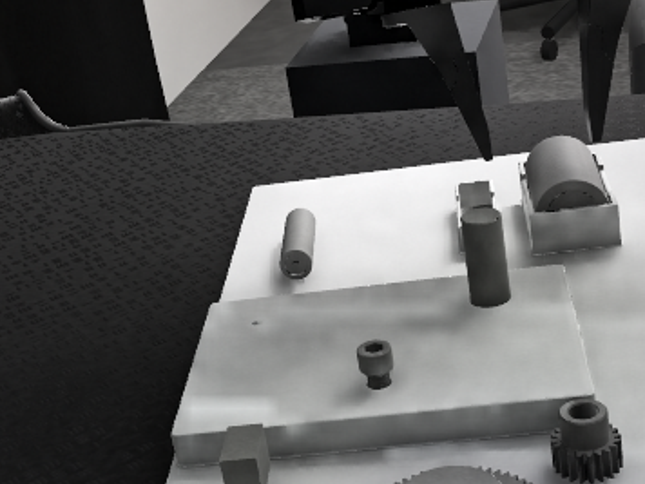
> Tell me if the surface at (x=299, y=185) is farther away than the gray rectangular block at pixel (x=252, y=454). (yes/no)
yes
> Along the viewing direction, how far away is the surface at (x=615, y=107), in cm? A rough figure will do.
77
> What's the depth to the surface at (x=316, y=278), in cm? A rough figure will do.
61
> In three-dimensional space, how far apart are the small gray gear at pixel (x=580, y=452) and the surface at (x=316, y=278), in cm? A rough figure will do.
20
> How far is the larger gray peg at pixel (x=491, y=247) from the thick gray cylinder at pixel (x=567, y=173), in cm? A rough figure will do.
9
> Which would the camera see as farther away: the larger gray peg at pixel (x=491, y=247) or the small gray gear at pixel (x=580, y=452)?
larger gray peg
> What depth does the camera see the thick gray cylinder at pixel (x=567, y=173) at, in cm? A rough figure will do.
59
